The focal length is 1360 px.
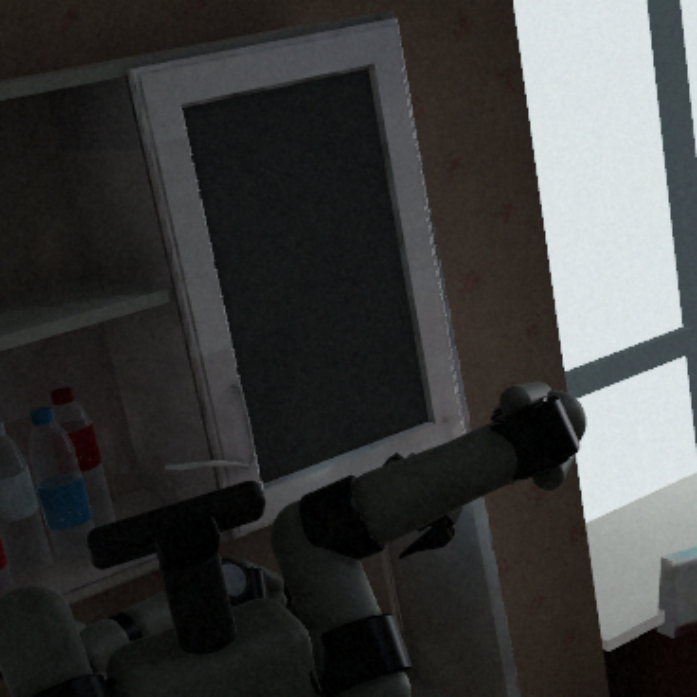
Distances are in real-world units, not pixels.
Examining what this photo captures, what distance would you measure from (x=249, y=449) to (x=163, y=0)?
27.71 inches

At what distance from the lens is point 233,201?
1.83 metres

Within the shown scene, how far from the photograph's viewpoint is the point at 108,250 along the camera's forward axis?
1.96 metres

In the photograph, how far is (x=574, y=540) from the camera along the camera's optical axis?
8.708 feet

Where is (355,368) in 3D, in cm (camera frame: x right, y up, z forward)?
(1.0, -2.9, 196.1)

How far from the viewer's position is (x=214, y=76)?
70.24 inches

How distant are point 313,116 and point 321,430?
17.30 inches

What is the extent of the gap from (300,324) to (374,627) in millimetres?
621

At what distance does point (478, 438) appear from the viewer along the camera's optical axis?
1.41 m

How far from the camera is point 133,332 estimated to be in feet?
6.47

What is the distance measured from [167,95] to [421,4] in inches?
28.19

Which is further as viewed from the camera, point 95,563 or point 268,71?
point 268,71

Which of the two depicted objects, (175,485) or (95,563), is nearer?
(95,563)

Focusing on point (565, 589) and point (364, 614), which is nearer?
point (364, 614)

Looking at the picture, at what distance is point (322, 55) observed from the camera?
1.86m

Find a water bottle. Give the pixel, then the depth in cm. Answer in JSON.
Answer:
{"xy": [48, 459], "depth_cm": 183.5}

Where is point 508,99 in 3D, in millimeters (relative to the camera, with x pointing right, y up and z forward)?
(286, 444, 2440)

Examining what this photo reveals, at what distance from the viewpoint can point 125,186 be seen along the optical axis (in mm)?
1839
